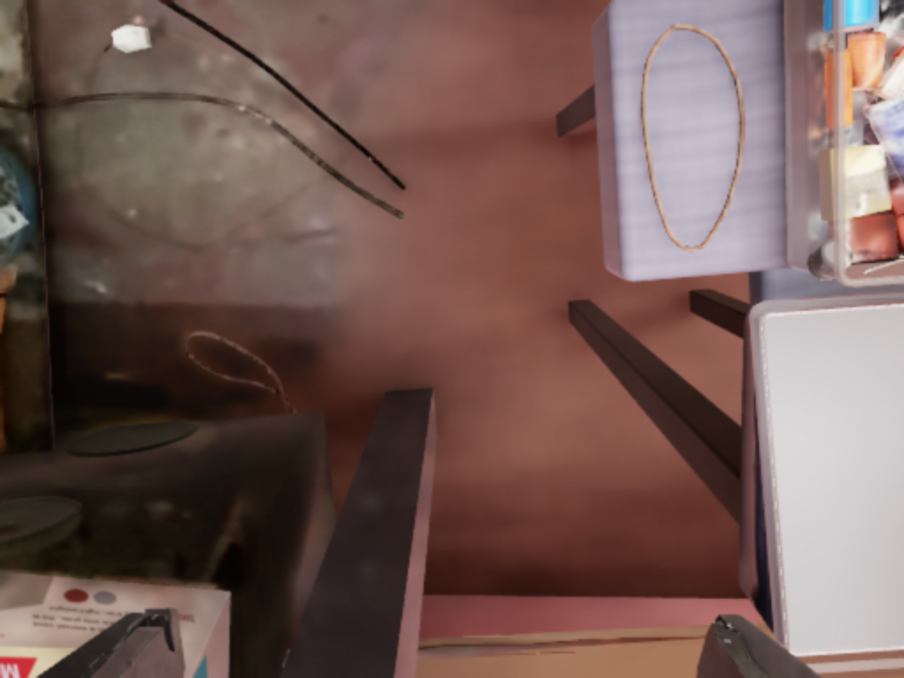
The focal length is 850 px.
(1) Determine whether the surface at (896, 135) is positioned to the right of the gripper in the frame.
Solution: yes
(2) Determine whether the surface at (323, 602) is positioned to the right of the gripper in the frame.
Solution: no
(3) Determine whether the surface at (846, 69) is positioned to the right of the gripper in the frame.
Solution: yes
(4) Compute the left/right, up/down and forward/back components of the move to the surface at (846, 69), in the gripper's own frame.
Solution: right by 0.108 m, up by 0.035 m, forward by 0.180 m
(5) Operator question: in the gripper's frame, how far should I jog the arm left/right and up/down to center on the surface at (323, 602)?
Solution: left by 0.076 m, down by 0.273 m
